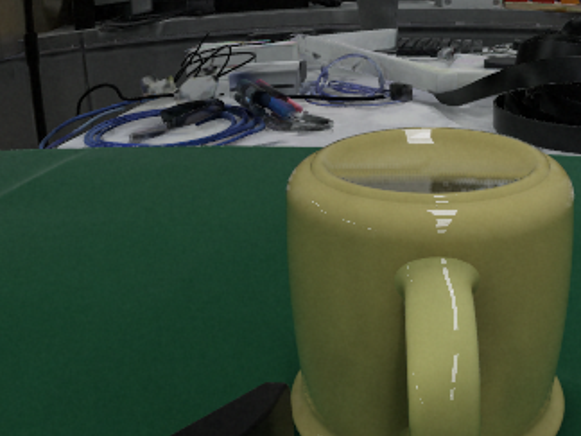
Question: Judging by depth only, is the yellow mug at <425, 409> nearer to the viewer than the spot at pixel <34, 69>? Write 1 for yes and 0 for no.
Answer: 1

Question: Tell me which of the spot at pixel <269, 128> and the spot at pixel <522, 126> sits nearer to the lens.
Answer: the spot at pixel <522, 126>

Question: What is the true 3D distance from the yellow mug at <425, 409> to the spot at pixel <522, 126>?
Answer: 502 mm

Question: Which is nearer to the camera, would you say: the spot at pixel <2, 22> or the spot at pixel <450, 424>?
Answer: the spot at pixel <450, 424>

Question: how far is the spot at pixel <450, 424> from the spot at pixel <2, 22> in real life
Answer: 1714 mm

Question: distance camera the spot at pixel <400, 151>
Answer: 199 mm

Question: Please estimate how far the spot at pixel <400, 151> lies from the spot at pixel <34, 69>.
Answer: 1481 mm

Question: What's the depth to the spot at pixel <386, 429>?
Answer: 176 mm

